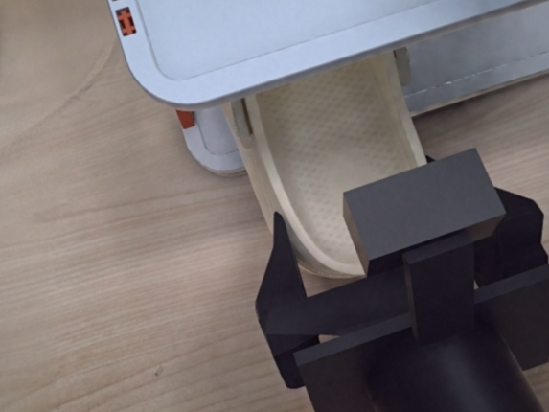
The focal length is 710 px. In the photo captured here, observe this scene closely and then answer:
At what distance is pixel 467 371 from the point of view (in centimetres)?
24.8

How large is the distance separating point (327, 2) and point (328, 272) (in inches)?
5.67

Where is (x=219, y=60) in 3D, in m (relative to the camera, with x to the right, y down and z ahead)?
(-0.019, -0.050, 0.242)

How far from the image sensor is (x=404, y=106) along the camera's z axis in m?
0.336

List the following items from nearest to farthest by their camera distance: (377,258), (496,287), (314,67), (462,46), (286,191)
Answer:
(377,258) < (314,67) < (496,287) < (286,191) < (462,46)

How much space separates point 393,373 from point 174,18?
0.149 metres

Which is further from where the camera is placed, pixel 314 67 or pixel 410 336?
pixel 410 336

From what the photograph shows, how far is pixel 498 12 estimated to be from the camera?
9.64 inches

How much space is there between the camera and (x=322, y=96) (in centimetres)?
36.7

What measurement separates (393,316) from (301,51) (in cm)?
10.3

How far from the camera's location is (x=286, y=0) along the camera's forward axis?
9.60 inches

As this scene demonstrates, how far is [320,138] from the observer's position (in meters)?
0.363

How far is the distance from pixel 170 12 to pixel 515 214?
15.2 cm

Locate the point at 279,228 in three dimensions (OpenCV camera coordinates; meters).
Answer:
(0.002, 0.010, 0.329)

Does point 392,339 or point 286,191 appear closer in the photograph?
point 392,339

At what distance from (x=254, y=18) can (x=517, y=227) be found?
0.133 m

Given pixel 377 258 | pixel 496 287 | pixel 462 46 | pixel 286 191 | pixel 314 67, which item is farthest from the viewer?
pixel 462 46

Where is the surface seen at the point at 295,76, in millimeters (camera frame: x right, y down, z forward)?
(7, -44, 242)

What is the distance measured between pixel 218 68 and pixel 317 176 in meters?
0.130

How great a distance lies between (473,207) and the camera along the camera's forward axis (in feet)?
0.677

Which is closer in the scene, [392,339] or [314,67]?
[314,67]

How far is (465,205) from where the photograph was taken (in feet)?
0.678

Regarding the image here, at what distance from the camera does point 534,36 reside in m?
0.403
